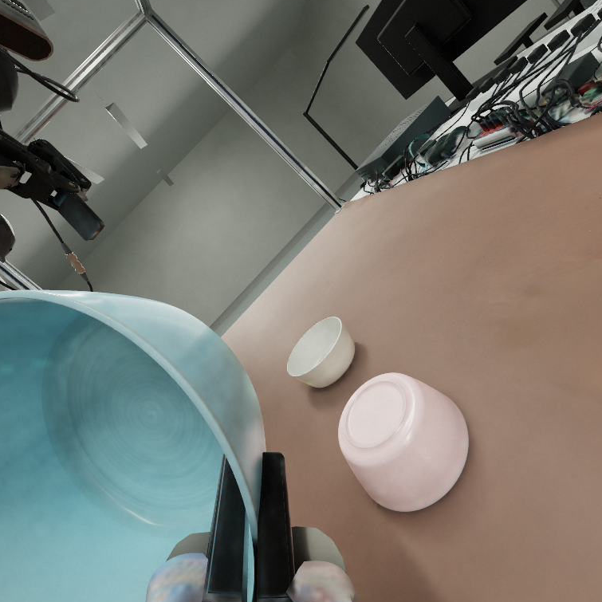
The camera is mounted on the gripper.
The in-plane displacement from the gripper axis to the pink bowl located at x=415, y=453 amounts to 121 mm right and 102 mm down.
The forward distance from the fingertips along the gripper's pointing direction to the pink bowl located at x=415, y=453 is 142 mm.
